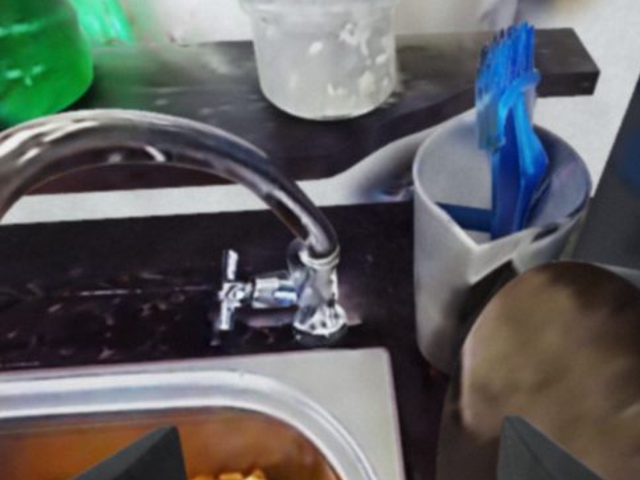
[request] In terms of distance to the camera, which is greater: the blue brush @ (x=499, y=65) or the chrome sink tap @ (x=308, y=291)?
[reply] the chrome sink tap
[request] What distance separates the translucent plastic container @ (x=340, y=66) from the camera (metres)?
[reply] about 0.306 m
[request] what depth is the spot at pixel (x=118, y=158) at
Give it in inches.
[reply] about 8.9 in
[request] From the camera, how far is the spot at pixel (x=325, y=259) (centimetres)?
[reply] about 35.3 cm
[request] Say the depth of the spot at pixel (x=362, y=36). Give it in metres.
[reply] about 0.300 m
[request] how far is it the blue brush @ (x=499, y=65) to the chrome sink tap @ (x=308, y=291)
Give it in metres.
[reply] about 0.194 m
